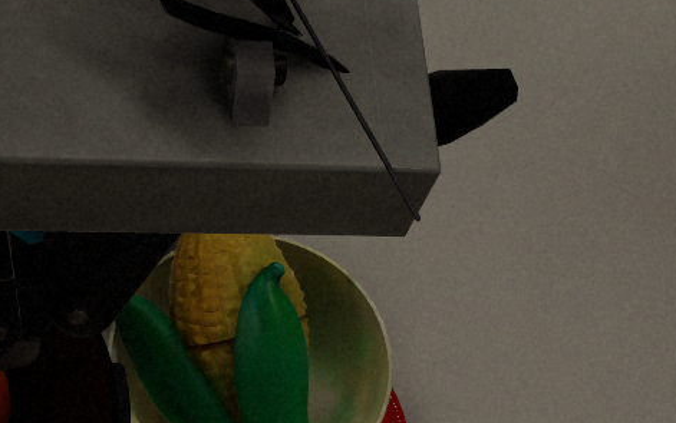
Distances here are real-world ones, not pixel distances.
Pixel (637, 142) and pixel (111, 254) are 12.1 in apart.
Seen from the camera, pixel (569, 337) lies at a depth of 26.3 in.
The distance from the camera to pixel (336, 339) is 24.2 in.
